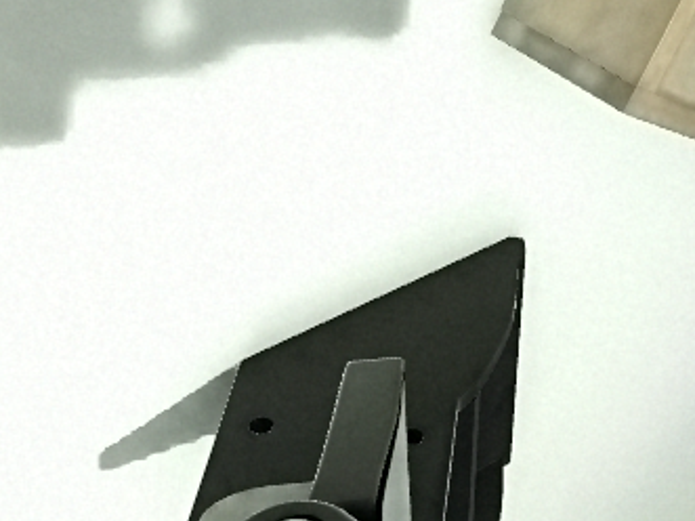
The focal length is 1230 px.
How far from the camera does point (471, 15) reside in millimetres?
315

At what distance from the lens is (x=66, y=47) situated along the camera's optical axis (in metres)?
0.255

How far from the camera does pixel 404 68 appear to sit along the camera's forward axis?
311 mm

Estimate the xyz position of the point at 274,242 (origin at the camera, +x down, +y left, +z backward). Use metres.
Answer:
(-0.005, 0.018, -0.316)

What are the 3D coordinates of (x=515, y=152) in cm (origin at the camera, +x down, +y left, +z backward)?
(-3.1, -4.9, -35.3)

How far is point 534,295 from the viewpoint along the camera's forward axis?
0.393 metres

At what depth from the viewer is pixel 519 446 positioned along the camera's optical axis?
17.05 inches

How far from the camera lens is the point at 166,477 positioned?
0.338 meters

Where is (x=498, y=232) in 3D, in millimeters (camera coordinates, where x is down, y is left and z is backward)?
(-8, -45, -367)

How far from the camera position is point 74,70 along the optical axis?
259 millimetres

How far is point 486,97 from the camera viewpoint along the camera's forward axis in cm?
33.4

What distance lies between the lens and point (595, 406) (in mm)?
450

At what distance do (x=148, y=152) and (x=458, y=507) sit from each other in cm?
13.7
